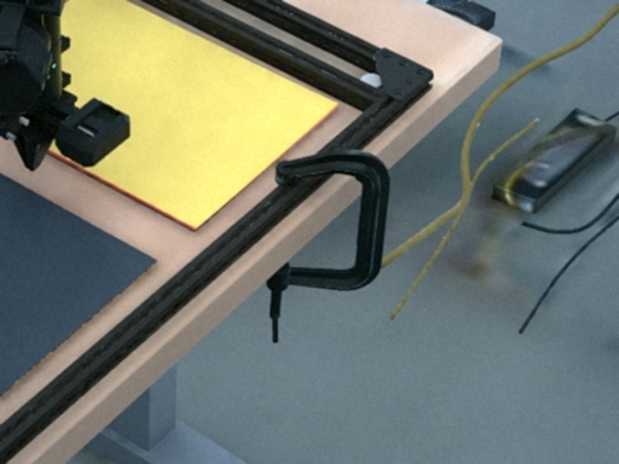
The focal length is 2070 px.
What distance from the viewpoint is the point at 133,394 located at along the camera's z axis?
1.75m

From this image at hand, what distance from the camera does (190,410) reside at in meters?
2.78

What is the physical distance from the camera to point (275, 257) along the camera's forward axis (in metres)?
1.87

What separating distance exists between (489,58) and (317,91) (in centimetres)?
19.1

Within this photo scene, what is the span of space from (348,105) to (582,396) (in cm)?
97.6

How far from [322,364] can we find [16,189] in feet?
3.44

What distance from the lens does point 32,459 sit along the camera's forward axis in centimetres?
165.5

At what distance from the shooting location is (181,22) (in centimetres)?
209.1

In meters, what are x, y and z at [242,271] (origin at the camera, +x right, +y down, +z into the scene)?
(-0.059, 0.035, 1.831)

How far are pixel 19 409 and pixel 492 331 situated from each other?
1.36 meters

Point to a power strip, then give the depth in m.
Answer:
(521, 180), 3.146 m

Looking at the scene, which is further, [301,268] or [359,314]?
[359,314]

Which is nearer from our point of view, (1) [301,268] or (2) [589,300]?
(1) [301,268]

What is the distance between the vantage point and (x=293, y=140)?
1.96 m

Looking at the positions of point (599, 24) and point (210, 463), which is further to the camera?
point (599, 24)

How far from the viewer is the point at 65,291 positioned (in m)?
1.79

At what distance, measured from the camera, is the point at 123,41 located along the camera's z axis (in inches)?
80.82

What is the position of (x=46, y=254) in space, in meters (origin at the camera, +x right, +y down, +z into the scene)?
(-0.231, 0.020, 1.822)
